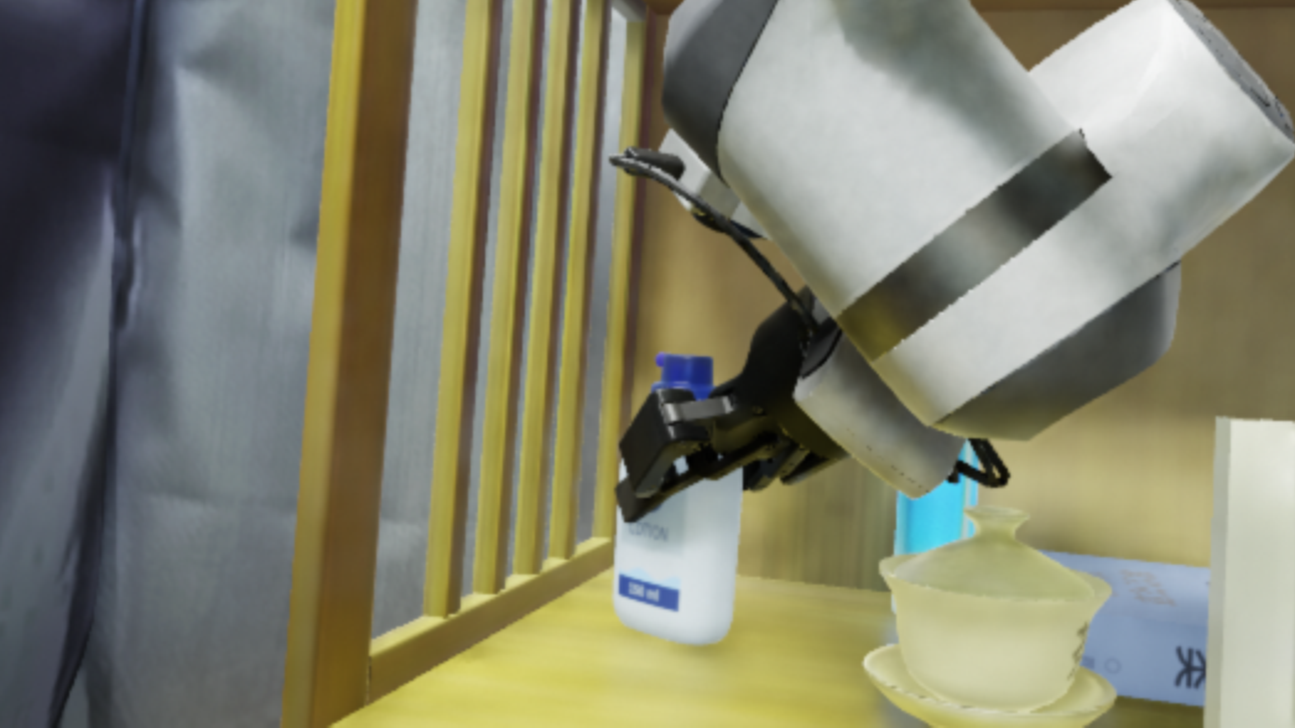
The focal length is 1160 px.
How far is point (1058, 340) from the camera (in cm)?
32.3
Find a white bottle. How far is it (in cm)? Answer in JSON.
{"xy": [684, 536], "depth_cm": 57.4}
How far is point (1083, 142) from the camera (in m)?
0.350
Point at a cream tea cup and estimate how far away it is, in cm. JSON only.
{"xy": [1028, 654], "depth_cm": 44.4}
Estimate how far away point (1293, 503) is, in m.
0.461
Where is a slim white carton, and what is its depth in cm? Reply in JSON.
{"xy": [1239, 642], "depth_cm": 46.0}
